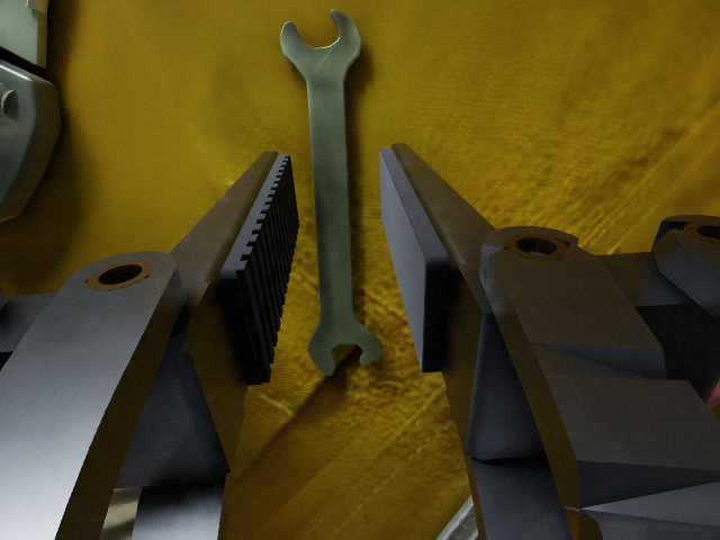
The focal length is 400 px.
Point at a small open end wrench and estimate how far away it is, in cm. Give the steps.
Position in the image: (339, 294)
Endpoints: (321, 47), (348, 344)
Apparent size = √((348 − 321)² + (344 − 47)²) = 298 px
True size ≈ 9.7 cm
Distance = focal length × true size ÷ apparent size = 400 × 9.7 ÷ 298 = 13.0 cm
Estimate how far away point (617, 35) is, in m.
0.128
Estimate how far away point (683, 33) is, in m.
0.129
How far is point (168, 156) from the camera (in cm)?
13.1
